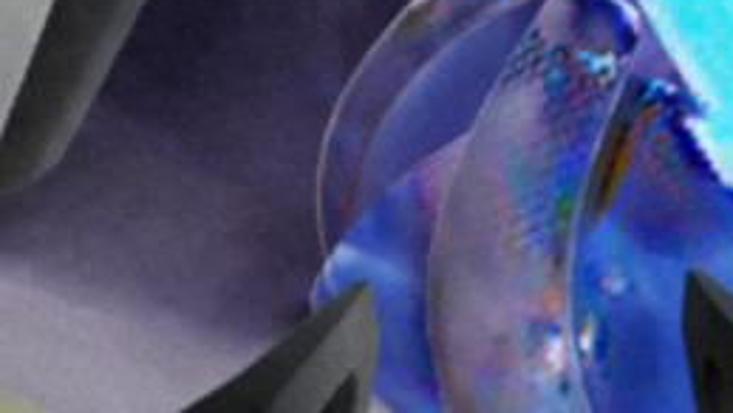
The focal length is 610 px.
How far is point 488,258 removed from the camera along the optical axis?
0.109 m

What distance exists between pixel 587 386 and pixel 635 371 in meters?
0.011

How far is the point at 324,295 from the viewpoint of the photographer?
14.6 centimetres

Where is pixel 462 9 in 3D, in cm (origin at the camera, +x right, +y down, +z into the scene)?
(1.9, -3.7, 11.3)

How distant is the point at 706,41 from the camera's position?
10.7 centimetres

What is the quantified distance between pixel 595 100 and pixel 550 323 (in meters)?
0.041

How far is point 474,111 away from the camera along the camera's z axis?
245 mm

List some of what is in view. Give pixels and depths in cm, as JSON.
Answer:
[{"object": "light blue pronged utensil", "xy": [717, 7], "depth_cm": 10.3}]

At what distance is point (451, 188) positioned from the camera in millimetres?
114

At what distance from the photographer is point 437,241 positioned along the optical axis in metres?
0.117

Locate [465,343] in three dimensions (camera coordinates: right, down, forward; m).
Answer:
(0.019, 0.024, 0.114)

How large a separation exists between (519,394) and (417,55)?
0.067m

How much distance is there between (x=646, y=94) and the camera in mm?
119

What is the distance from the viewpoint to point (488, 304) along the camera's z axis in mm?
110
